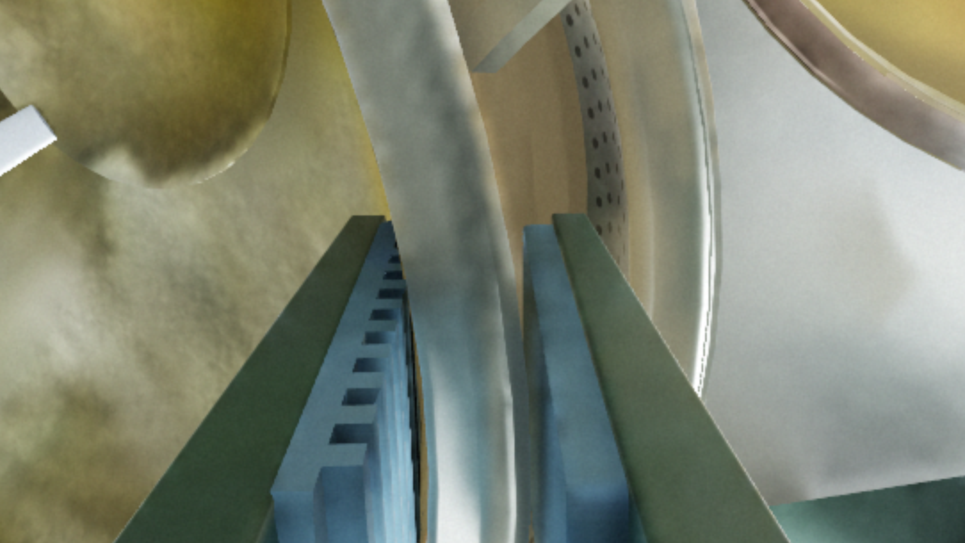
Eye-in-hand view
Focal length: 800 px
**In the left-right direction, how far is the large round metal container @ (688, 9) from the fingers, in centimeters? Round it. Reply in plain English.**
Compared with the fingertips, the large round metal container @ (688, 9) sits off to the side by 2 cm to the right.

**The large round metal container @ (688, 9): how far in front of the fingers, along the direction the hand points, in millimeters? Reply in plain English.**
Projected onto the approach axis, the distance from the fingertips to the large round metal container @ (688, 9) comes to 10 mm.

